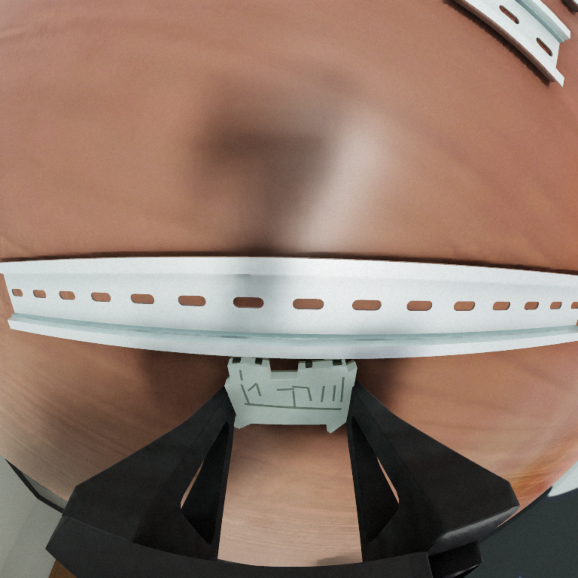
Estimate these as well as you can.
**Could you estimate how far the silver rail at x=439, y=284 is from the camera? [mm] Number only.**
91

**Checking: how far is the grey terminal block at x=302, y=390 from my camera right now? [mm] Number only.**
99

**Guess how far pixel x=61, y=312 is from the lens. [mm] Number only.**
98

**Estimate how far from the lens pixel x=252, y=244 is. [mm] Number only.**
88

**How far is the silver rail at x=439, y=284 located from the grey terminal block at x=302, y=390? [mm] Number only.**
61

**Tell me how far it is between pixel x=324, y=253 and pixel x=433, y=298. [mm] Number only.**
43

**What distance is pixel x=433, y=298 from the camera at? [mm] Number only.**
93

